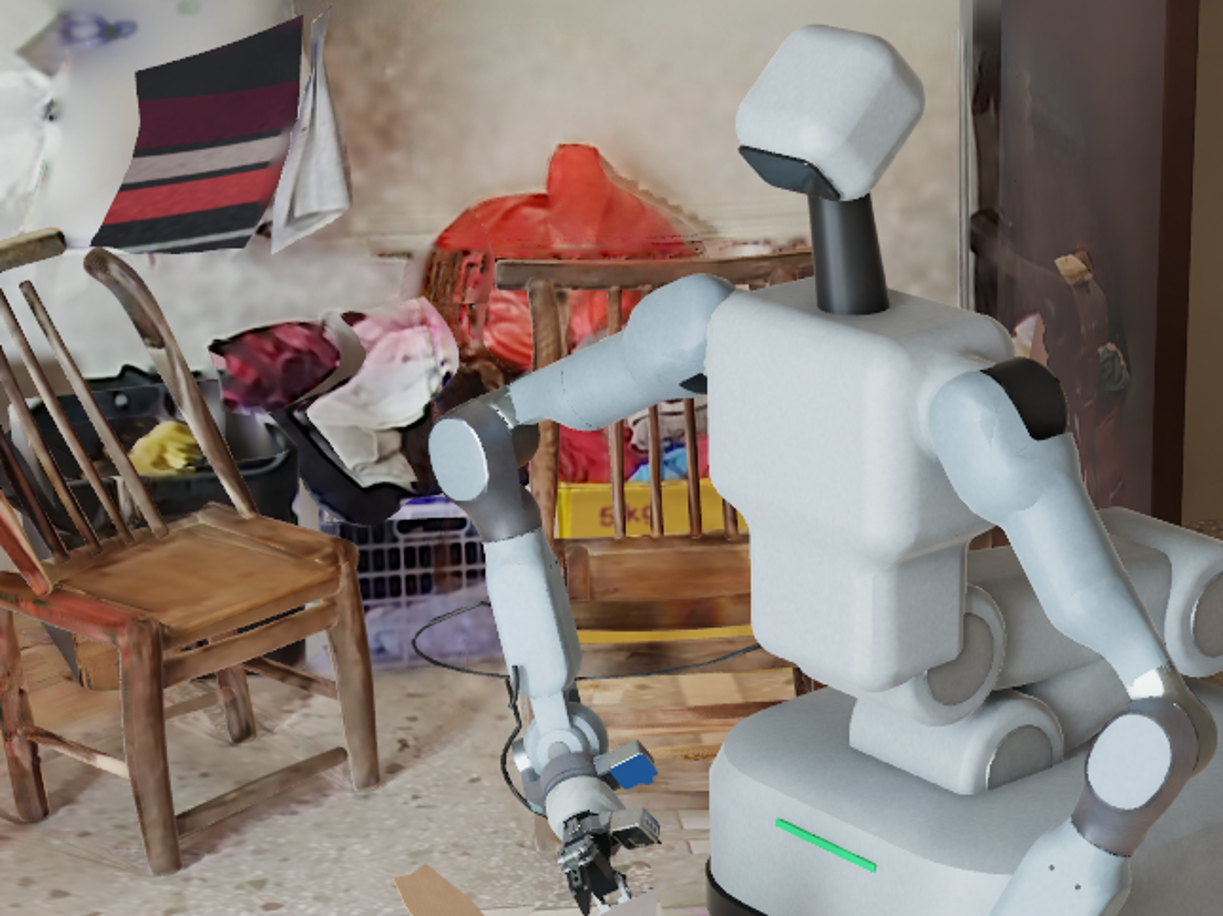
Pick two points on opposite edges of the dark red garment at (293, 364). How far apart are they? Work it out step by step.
Actual size ≈ 17.7 cm
Edges: (218, 383), (339, 354)
Size in pixels = √((339 − 218)² + (383 − 354)²) = 124 px
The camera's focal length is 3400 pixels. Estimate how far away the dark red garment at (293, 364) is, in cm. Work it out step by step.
Depth = focal length × actual size ÷ size in pixels = 3400 × 17.7 ÷ 124 = 485.3 cm
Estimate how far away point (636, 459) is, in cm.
455.3
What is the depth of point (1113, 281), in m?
4.30
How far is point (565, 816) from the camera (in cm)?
375.5
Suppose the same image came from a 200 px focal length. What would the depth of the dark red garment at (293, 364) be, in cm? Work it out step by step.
Depth = focal length × actual size ÷ size in pixels = 200 × 17.7 ÷ 124 = 28.5 cm
